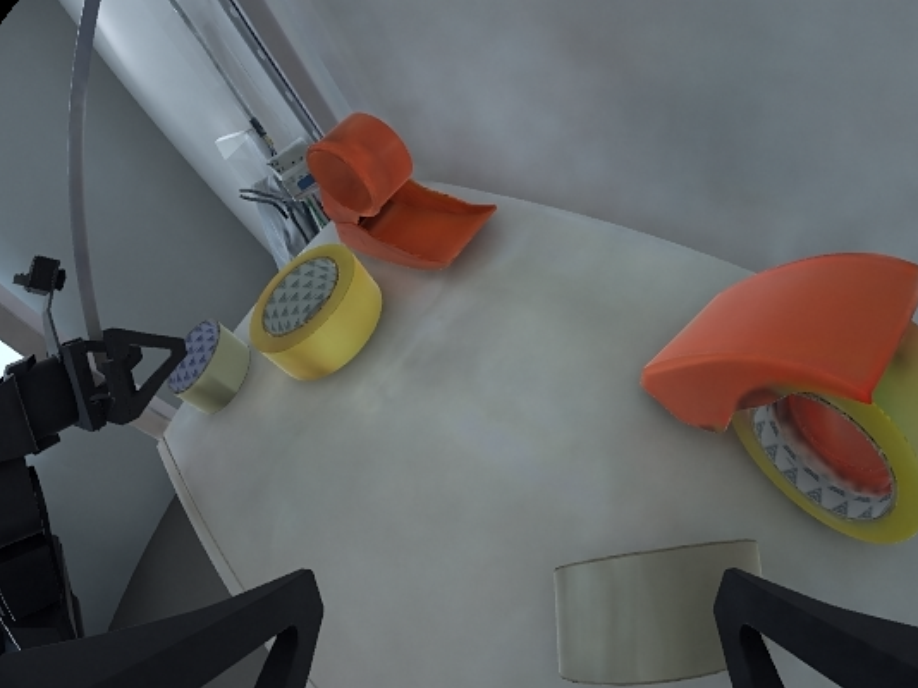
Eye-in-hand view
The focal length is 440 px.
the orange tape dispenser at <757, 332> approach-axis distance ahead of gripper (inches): 2.6
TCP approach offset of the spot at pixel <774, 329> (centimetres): 6.0
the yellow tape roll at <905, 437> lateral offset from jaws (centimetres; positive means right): +12.5
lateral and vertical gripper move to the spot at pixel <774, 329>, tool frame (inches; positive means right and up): (+3.6, +2.3)
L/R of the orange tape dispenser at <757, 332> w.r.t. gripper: right
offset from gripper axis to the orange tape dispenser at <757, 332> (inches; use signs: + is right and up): (+3.4, +2.2)
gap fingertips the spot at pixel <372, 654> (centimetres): 18.8
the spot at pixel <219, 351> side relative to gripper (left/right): left
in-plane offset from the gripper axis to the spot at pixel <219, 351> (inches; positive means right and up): (-10.6, +0.7)
